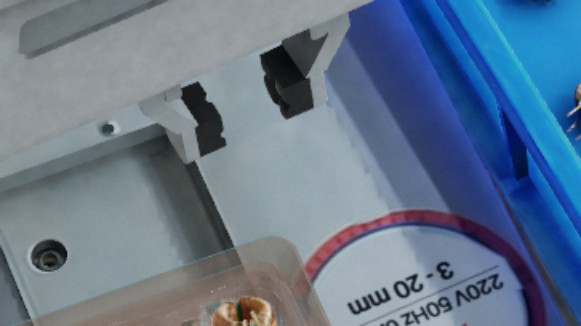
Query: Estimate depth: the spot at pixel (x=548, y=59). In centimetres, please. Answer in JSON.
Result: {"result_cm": 139}
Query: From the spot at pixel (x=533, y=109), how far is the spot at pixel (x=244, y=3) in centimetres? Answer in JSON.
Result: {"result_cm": 29}
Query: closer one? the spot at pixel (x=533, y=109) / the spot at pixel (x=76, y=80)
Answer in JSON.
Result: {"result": "spot at pixel (x=76, y=80)"}
